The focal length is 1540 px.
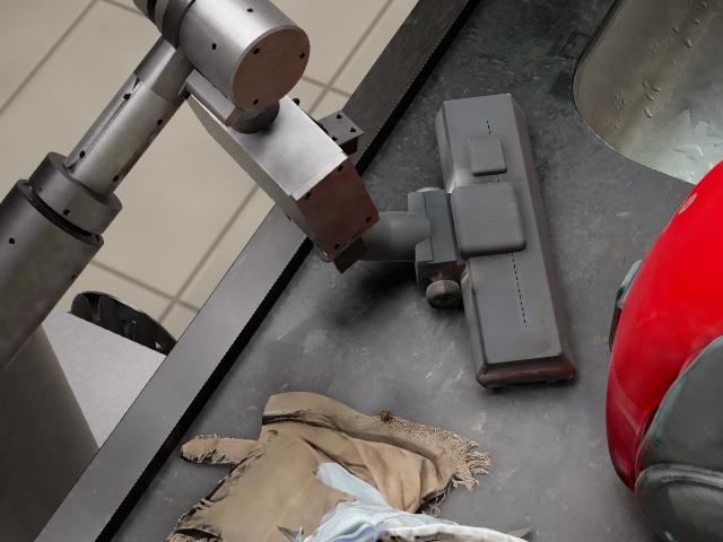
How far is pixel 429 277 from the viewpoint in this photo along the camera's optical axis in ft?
3.929

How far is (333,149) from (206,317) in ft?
0.958

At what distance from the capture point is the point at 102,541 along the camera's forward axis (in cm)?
110.9

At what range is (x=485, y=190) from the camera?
1.206 meters

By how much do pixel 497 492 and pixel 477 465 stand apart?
0.086 feet

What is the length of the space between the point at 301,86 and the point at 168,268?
0.390 meters

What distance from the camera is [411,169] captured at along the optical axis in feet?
4.224

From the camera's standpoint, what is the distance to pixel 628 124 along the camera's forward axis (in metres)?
1.536

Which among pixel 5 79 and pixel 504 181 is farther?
pixel 5 79

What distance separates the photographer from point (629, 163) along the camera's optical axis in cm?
127.6

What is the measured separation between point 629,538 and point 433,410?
6.86 inches

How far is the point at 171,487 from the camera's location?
3.747ft

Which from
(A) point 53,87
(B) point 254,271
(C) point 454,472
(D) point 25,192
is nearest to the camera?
(D) point 25,192

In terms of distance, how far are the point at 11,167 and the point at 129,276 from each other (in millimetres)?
294

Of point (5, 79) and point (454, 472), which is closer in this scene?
point (454, 472)

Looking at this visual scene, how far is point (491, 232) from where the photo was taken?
1.184 m

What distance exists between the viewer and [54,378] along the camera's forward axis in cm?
146.8

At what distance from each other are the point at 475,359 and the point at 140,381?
782 millimetres

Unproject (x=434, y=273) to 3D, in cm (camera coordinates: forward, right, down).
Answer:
(119.4, 5.7, 0.2)

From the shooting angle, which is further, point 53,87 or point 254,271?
point 53,87

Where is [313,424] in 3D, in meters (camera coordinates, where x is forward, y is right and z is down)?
(1.130, -0.035, 0.112)

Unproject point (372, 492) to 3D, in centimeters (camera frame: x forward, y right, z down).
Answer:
(90.8, 0.6, 13.1)

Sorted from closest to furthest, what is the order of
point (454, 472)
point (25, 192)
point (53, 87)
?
point (25, 192) → point (454, 472) → point (53, 87)
